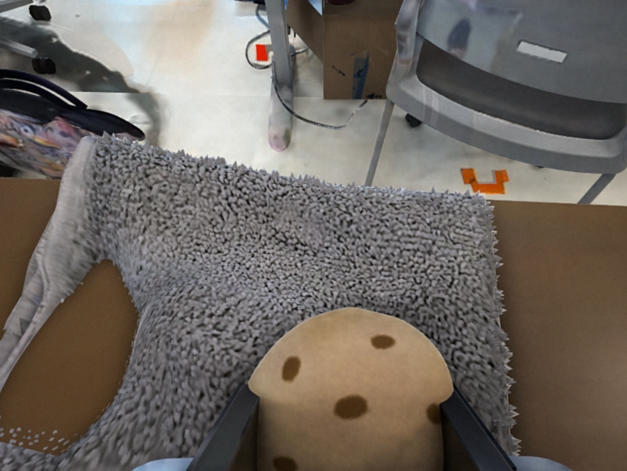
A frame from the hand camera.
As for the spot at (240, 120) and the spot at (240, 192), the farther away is the spot at (240, 120).
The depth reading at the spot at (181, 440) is 10.6cm.
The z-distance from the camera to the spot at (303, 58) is 154.3cm.
